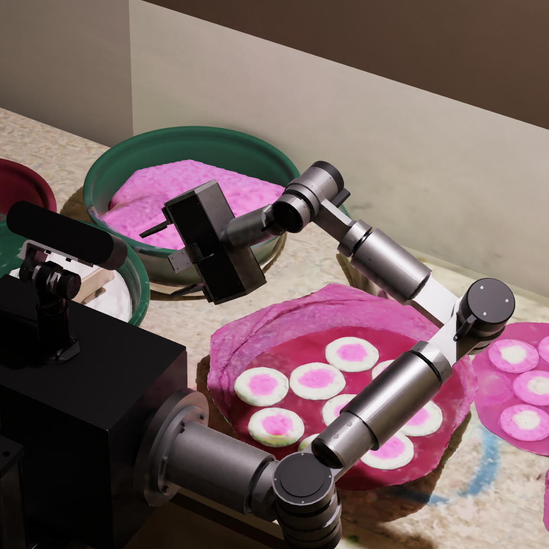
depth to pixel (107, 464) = 1.97 metres
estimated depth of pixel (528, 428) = 2.53 metres
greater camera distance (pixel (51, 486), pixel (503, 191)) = pixel (503, 191)
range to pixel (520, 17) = 2.51 metres
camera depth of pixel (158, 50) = 2.94 metres
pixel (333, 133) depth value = 2.83 metres
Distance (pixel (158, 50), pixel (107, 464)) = 1.16 metres
